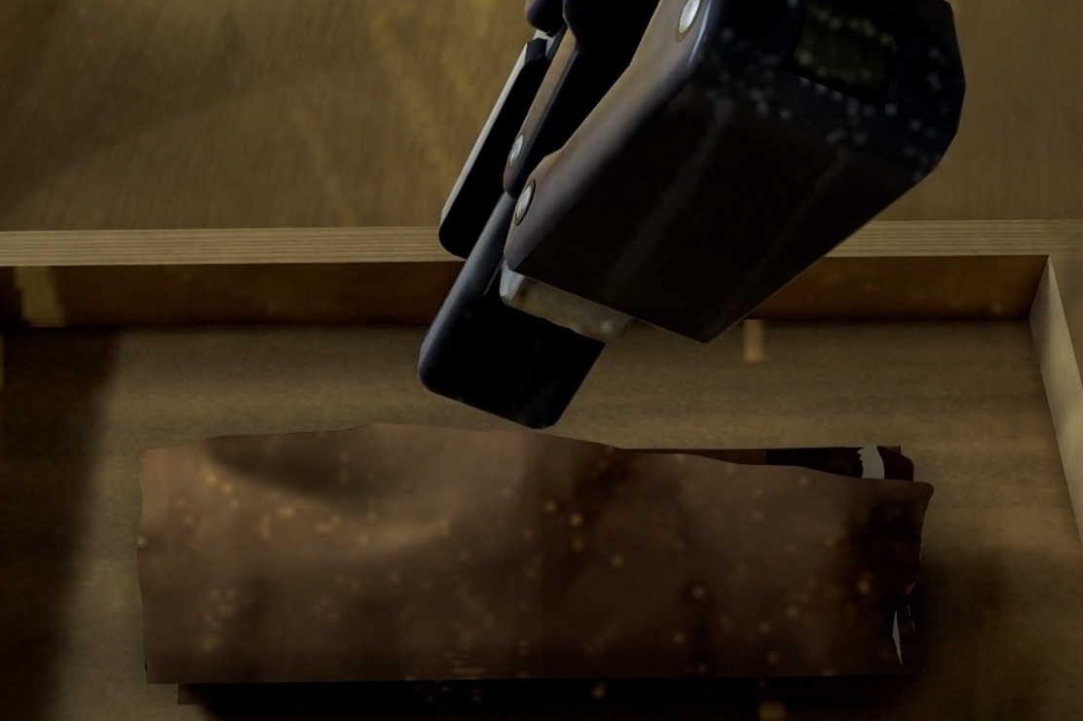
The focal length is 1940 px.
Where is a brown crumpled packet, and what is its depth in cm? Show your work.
Position in the image: (659, 615)
Edge pixels: (137, 565), (920, 557)
Size in pixels = sqrt((920 - 137)**2 + (565 - 557)**2) = 783 px
True size ~ 11.9 cm
Distance = focal length * true size / size in pixels = 1940 * 11.9 / 783 = 29.5 cm
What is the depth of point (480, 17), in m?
0.408
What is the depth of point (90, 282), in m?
0.338
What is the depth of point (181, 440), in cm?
33.2
